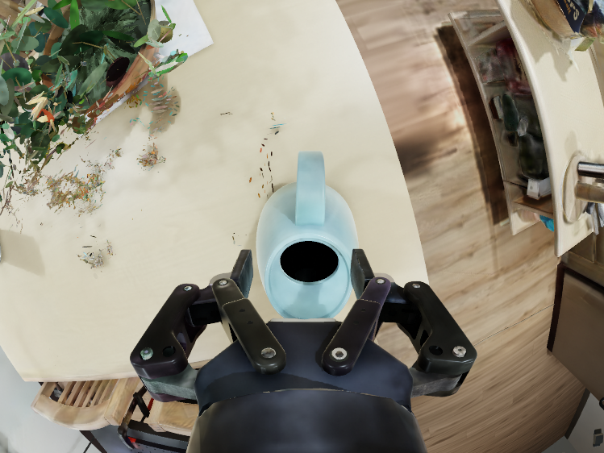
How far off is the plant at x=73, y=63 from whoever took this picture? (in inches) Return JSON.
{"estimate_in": 7.3}

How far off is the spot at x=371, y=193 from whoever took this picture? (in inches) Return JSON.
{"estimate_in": 15.5}

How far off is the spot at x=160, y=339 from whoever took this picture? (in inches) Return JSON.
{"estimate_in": 3.9}

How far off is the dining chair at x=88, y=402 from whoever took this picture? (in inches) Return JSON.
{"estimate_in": 19.7}

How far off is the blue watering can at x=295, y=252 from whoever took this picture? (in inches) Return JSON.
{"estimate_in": 16.2}

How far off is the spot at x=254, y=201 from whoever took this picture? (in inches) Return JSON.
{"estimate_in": 15.6}

